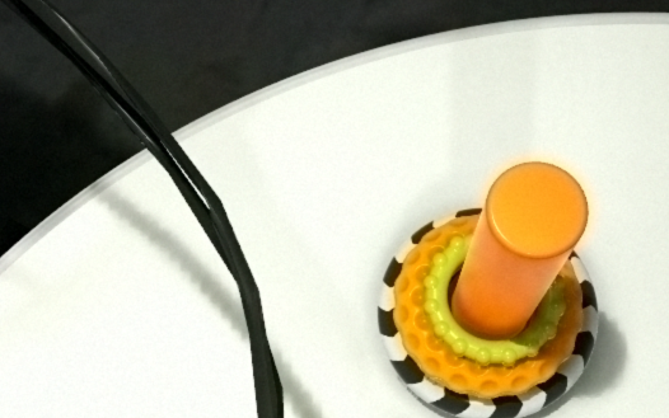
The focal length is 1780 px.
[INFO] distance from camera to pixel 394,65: 94 cm.
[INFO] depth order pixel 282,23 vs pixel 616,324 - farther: Pixel 282,23.
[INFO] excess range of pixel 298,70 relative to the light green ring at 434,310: 126 cm.
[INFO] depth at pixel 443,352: 84 cm.
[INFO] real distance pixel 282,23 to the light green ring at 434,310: 132 cm.
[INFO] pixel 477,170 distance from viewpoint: 92 cm.
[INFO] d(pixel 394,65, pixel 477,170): 7 cm.
